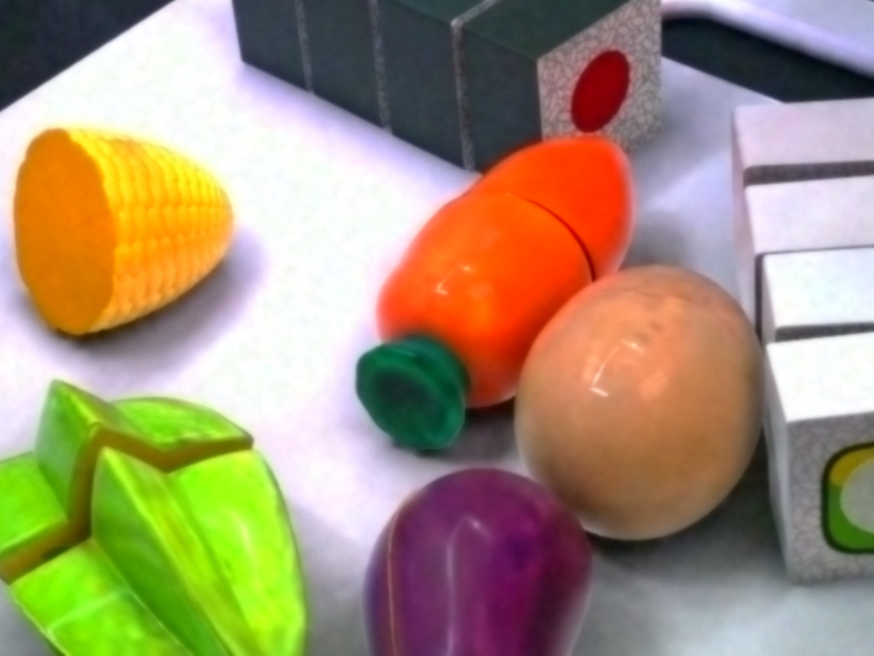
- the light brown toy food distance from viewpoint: 50.3 cm
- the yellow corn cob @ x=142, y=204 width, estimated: 4.4 cm
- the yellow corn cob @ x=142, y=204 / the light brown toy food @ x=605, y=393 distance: 11.4 cm
